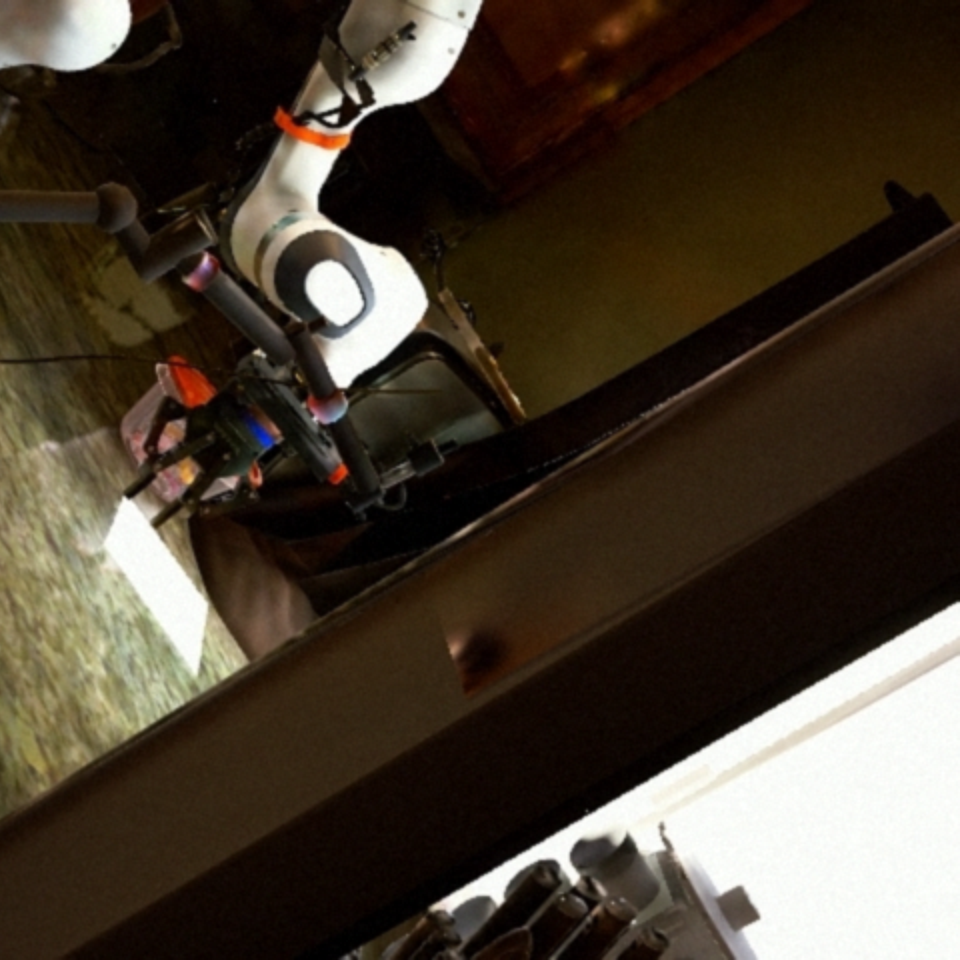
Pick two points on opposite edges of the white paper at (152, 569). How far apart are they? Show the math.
Actual size ≈ 15.0 cm
Endpoints: (116, 517), (201, 639)
Apparent size = √((201 - 116)² + (639 - 517)²) = 149 px
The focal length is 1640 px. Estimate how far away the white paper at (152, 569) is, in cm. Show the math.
Depth = focal length × actual size / apparent size = 1640 × 15.0 / 149 = 165.1 cm
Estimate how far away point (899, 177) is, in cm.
207.0
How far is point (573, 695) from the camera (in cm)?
61.4
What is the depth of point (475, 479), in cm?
198.6
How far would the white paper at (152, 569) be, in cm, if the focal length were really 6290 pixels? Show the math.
Depth = focal length × actual size / apparent size = 6290 × 15.0 / 149 = 633.2 cm
